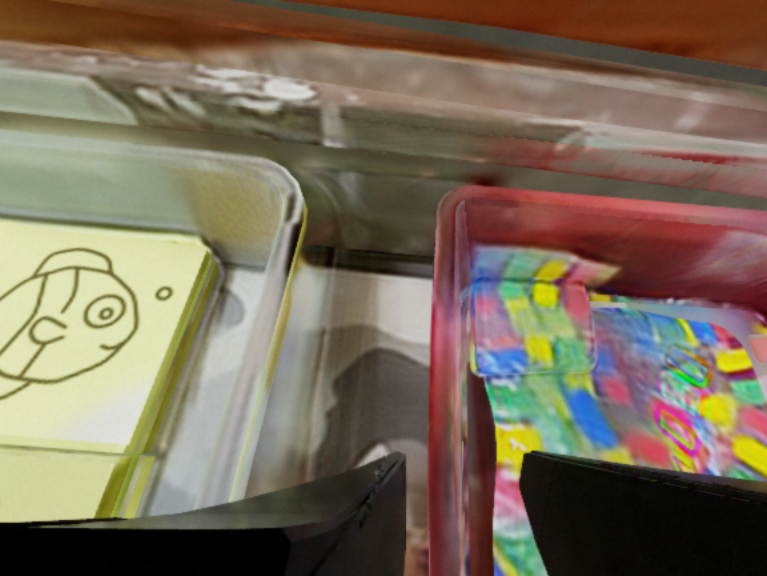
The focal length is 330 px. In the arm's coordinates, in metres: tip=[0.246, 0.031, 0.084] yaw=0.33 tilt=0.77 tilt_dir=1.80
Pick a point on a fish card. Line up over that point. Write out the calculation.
Fish card: at (13, 367)
Where the gripper would land: (455, 444)
Error right in the picture ≈ -0.155 m
Error up in the picture ≈ 0.025 m
Picture right, in the arm's axes = (cos(yaw), sin(yaw)) = (cos(0.33), sin(0.33)) = (0.946, 0.324)
Picture up, in the arm's axes = (-sin(yaw), cos(yaw)) = (-0.324, 0.946)
Move = error right × picture right + error up × picture up = -0.155 × (0.946, 0.324) + 0.025 × (-0.324, 0.946) = (-0.155, -0.027) m
New position = tip + move = (0.246, 0.031) + (-0.155, -0.027) = (0.091, 0.004) m
Length of the move = √((-0.155)² + (-0.027)²) = 0.157 m
Lined up before moving (within 0.02 m)? 0.157 ≥ 0.02, so no
